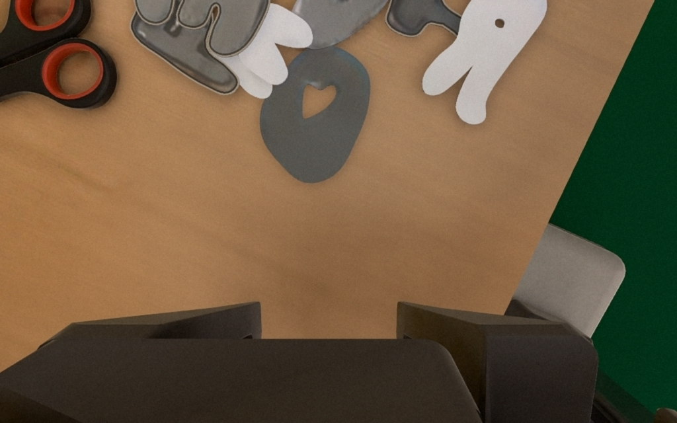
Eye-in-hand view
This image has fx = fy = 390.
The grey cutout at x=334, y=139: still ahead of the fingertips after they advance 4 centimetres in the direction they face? yes
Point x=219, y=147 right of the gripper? no
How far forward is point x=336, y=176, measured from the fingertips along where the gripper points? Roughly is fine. Approximately 7 centimetres.
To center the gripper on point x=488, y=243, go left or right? I'm going with right.
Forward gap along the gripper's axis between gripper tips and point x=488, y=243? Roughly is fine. 6 centimetres or so.
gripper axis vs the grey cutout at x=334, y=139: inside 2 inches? no
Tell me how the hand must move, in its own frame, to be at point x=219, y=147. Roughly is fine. Go 6 centimetres to the left, 6 centimetres up and 7 centimetres forward.
